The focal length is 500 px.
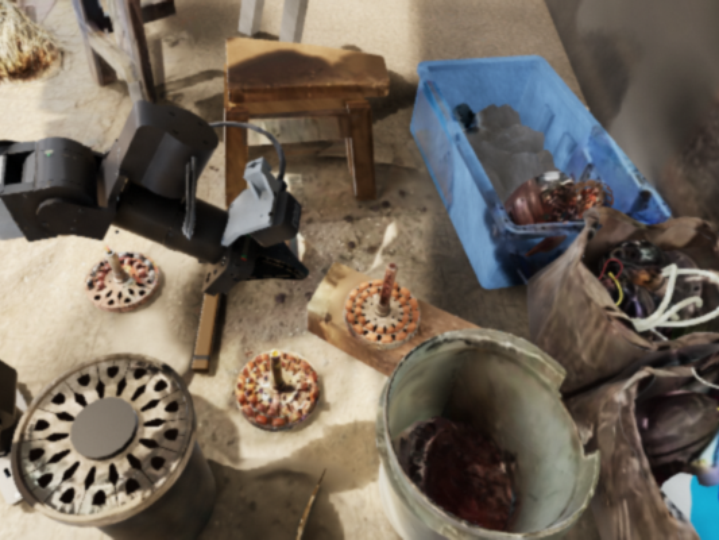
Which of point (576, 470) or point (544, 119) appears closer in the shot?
point (576, 470)

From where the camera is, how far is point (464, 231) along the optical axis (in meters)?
1.014

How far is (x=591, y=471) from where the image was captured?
1.746 feet

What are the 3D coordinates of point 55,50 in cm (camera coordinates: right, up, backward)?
(-80.8, 58.4, -130.5)

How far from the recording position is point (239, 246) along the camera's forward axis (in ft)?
1.581

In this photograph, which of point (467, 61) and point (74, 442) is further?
point (467, 61)

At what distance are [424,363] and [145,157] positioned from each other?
403 millimetres

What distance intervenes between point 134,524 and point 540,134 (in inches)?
42.46

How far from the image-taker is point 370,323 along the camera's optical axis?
78.5 centimetres

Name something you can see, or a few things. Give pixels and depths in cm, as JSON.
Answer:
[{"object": "large dark cylinder", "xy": [92, 439], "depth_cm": 46.3}, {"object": "grey plastic bucket", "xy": [463, 388], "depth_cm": 71.1}, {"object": "small stator", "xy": [269, 390], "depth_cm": 78.3}]

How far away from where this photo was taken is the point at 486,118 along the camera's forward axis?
1247 mm

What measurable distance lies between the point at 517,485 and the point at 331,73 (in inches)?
29.52

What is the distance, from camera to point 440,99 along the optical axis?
1.053 m

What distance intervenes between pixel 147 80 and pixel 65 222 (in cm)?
88.8

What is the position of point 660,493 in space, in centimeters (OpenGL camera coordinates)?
(33.2, -24.7, -57.2)

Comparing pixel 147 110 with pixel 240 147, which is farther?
pixel 240 147

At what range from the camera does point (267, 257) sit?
1.652 feet

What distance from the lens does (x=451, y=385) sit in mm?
707
